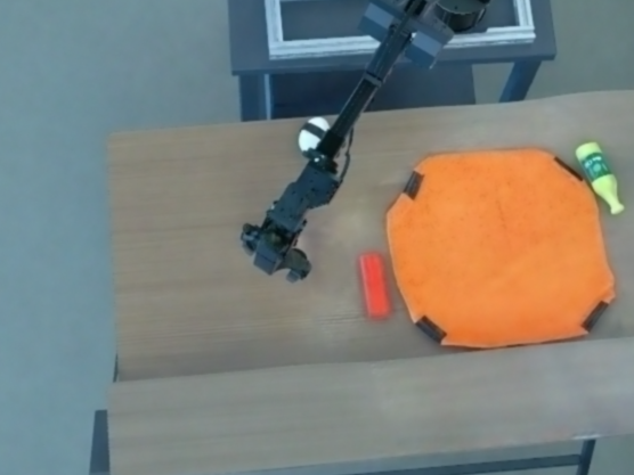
The 3D distance between point x=145, y=242 and the orange cloth at pixel x=485, y=219 comes to 0.47 metres.
The z-distance from the camera to the red block at pixel x=372, y=267 is 1.78 metres.
The Euclidean distance from the yellow green bottle at pixel x=603, y=175 to the red block at pixel x=372, y=267 measures 0.35 metres.
Looking through the camera, the yellow green bottle at pixel x=603, y=175 is about 1.81 metres away.
From the viewpoint of this photo, the orange cloth at pixel x=485, y=219 is 1.82 metres away.
